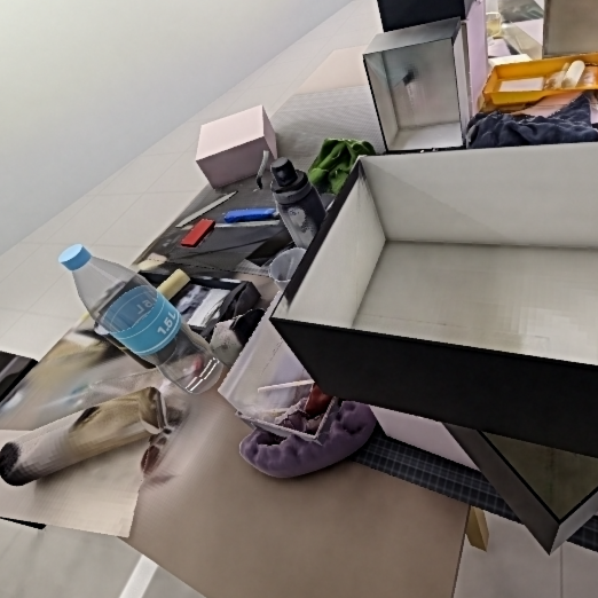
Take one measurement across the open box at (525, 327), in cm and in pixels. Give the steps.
Real span ≈ 23.1 cm
Edge pixels: (500, 435), (569, 143)
Apparent span = √((569 − 500)² + (435 − 143)²) = 300 px
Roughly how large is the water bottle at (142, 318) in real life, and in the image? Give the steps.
Real span ≈ 30.7 cm
Edge pixels: (64, 251), (216, 382)
Apparent span = √((216 − 64)² + (382 − 251)²) = 201 px
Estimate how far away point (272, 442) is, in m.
0.552
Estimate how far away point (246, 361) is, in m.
0.582
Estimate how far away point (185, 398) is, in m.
0.688
